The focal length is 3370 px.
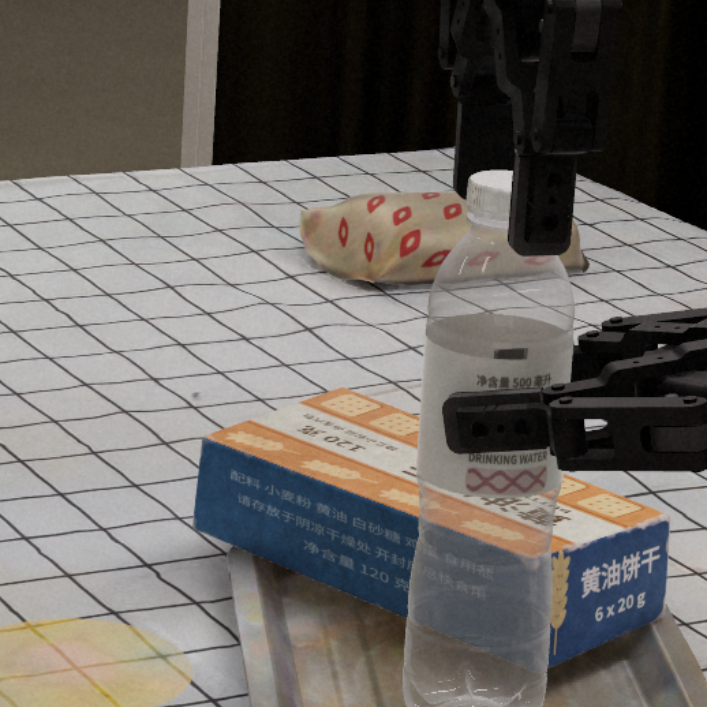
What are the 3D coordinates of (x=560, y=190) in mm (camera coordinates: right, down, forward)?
(74, -59, 1208)

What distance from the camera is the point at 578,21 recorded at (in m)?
1.164

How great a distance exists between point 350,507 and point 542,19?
0.300 metres

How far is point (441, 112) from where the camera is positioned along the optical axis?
95.17 inches

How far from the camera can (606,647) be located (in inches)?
55.65

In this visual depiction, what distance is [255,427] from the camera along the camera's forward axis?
58.08 inches

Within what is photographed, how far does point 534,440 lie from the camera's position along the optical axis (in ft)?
4.038

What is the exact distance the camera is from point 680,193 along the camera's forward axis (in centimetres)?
243.6

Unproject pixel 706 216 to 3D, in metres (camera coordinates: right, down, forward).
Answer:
(0.257, -0.100, 2.446)

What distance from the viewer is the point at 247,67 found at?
2.424 m

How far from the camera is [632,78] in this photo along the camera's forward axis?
2404 millimetres

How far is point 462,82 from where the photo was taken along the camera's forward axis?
49.93 inches

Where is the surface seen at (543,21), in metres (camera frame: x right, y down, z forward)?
(0.066, -0.116, 1.173)
